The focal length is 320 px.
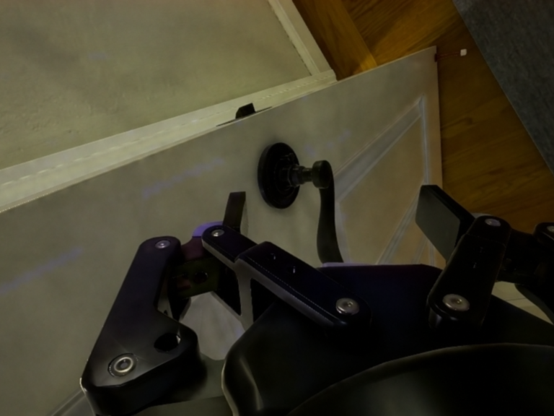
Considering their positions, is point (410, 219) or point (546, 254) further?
point (410, 219)

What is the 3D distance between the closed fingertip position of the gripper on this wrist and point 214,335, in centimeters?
16.8

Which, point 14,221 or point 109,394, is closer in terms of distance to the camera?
point 109,394

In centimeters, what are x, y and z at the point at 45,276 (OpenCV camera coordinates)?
(-11.6, 3.4, 16.1)

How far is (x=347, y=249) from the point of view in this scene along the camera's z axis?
464mm

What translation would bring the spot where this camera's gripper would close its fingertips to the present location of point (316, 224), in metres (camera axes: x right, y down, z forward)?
(0.020, 0.026, 0.212)

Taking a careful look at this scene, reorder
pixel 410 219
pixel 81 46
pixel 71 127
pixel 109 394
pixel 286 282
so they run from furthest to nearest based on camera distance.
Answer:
pixel 410 219 → pixel 81 46 → pixel 71 127 → pixel 286 282 → pixel 109 394

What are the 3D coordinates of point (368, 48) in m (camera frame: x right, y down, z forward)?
(0.303, -0.525, 1.058)

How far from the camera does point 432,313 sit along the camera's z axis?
75mm

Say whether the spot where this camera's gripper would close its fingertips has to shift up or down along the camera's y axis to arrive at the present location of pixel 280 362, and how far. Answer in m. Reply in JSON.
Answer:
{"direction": "down", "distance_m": 0.040}

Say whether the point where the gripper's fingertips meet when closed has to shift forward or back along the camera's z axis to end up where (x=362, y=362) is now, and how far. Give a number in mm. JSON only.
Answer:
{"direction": "back", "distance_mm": 104}

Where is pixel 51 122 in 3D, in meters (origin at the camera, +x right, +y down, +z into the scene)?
(-0.339, -0.129, 0.485)

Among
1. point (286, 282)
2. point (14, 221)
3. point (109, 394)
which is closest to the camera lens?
point (109, 394)

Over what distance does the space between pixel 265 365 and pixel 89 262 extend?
0.148 metres

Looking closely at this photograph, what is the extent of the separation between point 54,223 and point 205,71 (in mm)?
661

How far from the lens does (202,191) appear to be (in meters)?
0.242

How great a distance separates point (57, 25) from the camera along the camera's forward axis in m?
0.543

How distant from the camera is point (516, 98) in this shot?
904 millimetres

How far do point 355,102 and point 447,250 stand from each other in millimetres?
380

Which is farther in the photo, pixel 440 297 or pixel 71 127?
pixel 71 127

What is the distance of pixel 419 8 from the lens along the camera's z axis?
938 millimetres

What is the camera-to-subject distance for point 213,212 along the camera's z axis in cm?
25.1

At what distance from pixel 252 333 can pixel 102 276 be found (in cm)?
14.2

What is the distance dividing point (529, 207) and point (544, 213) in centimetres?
4.2

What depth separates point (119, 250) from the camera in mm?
191

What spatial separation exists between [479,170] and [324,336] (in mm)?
1168

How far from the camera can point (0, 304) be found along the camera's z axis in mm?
147
